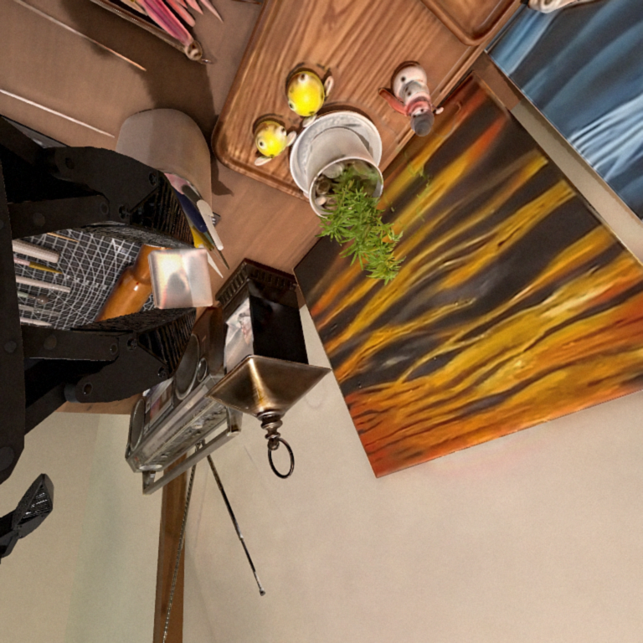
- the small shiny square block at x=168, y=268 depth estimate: 180 millimeters
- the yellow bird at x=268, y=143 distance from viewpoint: 316 millimeters
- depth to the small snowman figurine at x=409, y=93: 289 millimeters
